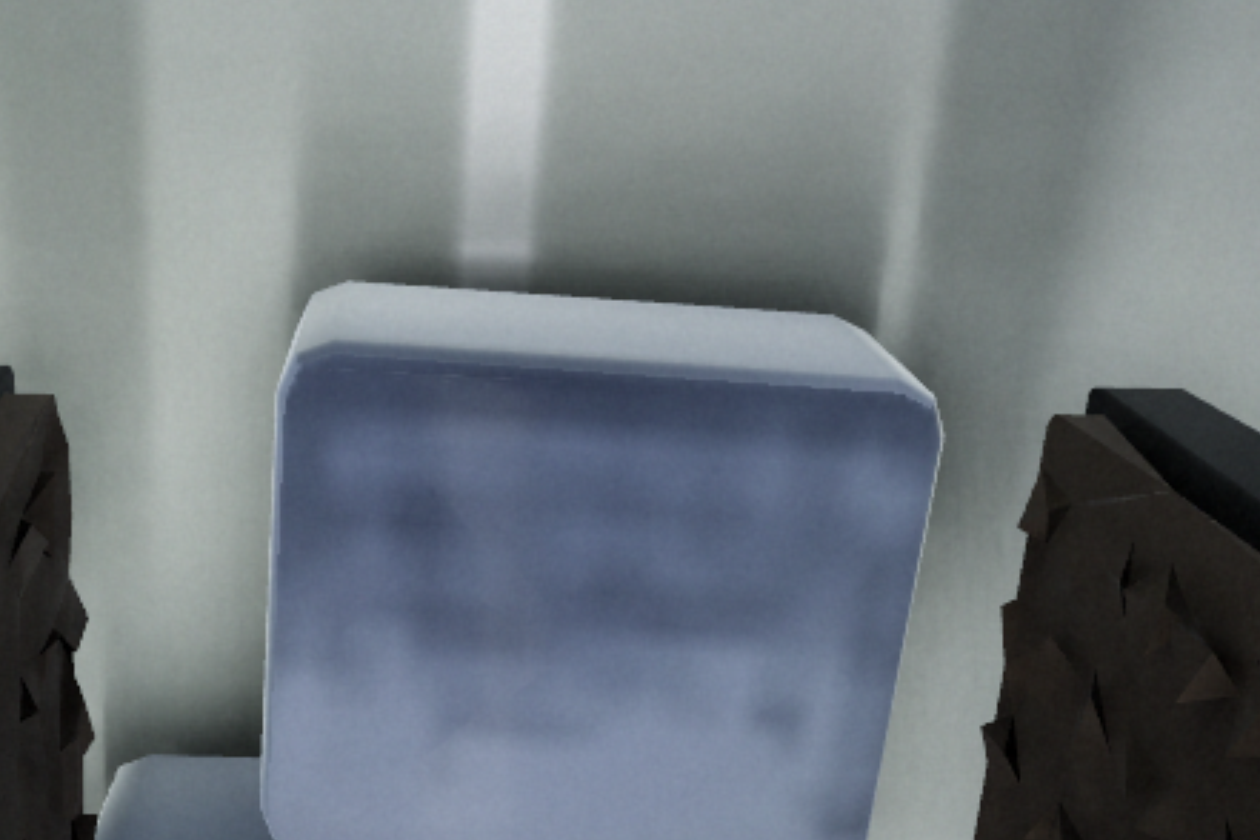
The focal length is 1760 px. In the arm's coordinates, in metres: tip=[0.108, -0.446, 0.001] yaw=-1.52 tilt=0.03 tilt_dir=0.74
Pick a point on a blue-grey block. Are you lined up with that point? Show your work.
Blue-grey block: at (492, 621)
Going straight down, the gripper lands at: (533, 610)
Error right in the picture ≈ -0.002 m
Error up in the picture ≈ -0.001 m
Picture right, in the arm's axes = (cos(yaw), sin(yaw)) = (cos(-1.52), sin(-1.52)) = (0.051, -0.999)
Picture up, in the arm's axes = (-sin(yaw), cos(yaw)) = (0.999, 0.051)
Move = error right · picture right + error up · picture up = -0.002 · (0.051, -0.999) + (-0.001) · (0.999, 0.051) = (-0.001, 0.002) m
Target = tip + move = (0.108, -0.446) + (-0.001, 0.002) = (0.107, -0.444) m
Length of the move = √((-0.001)² + 0.002²) = 0.002 m
Lined up (within 0.02 m)? 0.002 < 0.02, so yes
